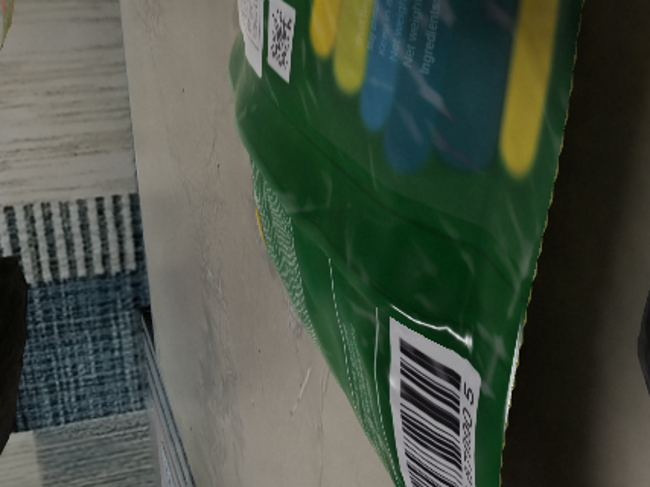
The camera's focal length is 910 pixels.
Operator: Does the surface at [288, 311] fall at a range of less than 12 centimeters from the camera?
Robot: No
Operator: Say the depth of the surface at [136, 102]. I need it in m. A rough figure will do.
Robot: 0.57 meters
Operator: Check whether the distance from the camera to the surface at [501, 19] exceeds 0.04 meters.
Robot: Yes
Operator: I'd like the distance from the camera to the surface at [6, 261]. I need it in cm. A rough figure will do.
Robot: 10 centimeters
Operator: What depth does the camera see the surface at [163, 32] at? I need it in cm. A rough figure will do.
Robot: 43 centimeters
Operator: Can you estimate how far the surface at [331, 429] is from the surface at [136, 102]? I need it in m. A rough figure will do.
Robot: 0.37 meters
